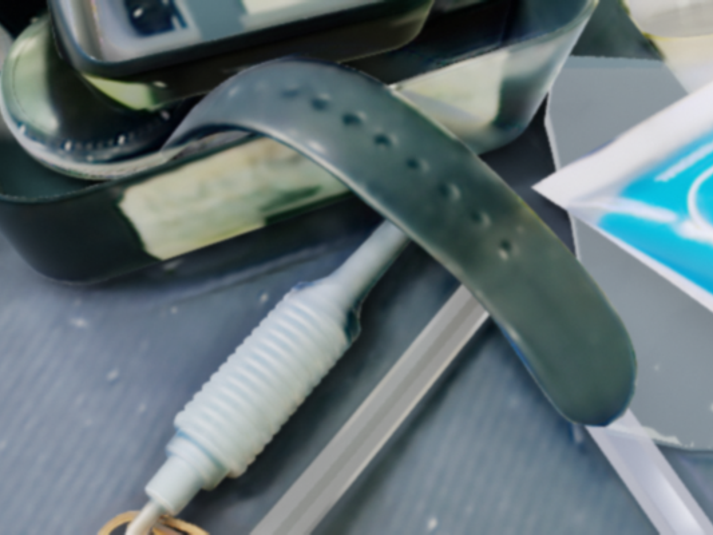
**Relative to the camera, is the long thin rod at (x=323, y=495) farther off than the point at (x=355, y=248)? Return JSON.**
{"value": false}

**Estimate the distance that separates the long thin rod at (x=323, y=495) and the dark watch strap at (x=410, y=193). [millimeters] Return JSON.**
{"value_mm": 55}

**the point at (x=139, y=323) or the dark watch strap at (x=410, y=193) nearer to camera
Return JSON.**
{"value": "dark watch strap at (x=410, y=193)"}

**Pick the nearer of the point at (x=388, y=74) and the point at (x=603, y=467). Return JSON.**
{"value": "point at (x=603, y=467)"}

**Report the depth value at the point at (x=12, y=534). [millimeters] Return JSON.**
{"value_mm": 223}

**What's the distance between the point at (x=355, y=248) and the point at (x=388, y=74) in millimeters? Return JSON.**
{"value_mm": 43}

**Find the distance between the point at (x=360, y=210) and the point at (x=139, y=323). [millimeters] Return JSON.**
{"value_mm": 53}

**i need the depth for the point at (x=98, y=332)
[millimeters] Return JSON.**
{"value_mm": 246}

